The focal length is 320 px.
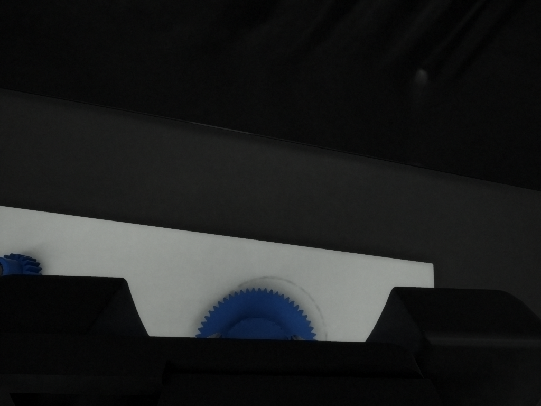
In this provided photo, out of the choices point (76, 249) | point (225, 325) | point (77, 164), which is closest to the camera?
point (225, 325)

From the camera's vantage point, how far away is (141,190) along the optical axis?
0.202 m

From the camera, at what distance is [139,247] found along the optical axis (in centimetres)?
18.4

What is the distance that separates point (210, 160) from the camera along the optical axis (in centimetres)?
20.9

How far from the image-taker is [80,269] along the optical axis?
0.179 m

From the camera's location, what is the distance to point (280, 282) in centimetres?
17.8

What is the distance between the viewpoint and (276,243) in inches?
7.30

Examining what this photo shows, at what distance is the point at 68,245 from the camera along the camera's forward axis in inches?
7.22

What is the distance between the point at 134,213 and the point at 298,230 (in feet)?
0.335

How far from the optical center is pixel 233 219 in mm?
196

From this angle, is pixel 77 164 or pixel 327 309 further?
pixel 77 164

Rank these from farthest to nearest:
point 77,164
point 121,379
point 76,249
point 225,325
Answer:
point 77,164
point 76,249
point 225,325
point 121,379

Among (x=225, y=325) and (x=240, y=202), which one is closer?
(x=225, y=325)

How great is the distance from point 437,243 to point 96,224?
0.674ft

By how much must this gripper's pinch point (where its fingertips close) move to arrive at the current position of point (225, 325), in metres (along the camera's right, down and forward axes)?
(-0.015, -0.004, 0.010)

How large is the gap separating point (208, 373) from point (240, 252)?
0.149m

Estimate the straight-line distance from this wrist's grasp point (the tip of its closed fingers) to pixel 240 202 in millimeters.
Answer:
83

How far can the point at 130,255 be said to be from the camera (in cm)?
18.2

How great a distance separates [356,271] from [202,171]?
0.114 m

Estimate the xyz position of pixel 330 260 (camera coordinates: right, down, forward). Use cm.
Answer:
(3.5, 3.3, 18.2)

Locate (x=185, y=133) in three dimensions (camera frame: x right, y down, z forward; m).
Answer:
(-0.058, -0.047, 0.216)

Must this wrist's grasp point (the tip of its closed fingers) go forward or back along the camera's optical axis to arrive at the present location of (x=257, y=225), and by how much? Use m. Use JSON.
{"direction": "forward", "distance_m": 0.045}

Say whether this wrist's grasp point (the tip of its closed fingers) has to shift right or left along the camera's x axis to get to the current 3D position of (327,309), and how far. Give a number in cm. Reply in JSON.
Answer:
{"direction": "right", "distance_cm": 3.9}

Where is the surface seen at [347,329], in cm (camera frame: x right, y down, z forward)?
(4.1, 6.8, 17.1)

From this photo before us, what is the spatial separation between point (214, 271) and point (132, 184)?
0.260 feet

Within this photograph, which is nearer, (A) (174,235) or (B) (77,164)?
(A) (174,235)

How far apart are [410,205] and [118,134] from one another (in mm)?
199
